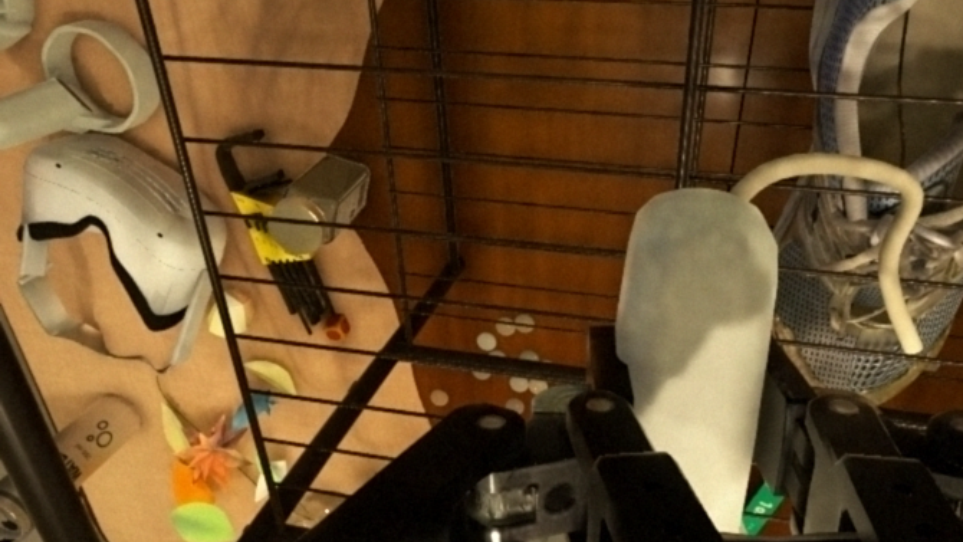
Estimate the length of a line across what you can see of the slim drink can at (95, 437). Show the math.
True span: about 5.6 cm
Edge pixels: (78, 416), (111, 455)
Span in the image = sqrt((111 - 78)^2 + (455 - 416)^2) = 51 px
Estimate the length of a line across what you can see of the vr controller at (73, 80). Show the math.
True span: about 9.1 cm
Edge pixels: (66, 24), (81, 133)
Span in the image = sqrt((81 - 66)^2 + (133 - 24)^2) = 110 px
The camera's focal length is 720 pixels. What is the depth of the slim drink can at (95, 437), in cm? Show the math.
Distance from the camera = focal length * true span / span in the image = 720 * 5.6 / 51 = 79.1 cm
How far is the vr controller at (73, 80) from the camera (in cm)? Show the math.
Distance from the camera = focal length * true span / span in the image = 720 * 9.1 / 110 = 59.6 cm
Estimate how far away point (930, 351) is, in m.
0.380
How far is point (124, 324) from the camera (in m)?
0.787
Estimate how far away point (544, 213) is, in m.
0.607
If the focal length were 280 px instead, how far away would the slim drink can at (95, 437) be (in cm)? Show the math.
Distance from the camera = focal length * true span / span in the image = 280 * 5.6 / 51 = 30.7 cm
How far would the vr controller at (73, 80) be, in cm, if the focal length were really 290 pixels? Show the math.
Distance from the camera = focal length * true span / span in the image = 290 * 9.1 / 110 = 24.0 cm
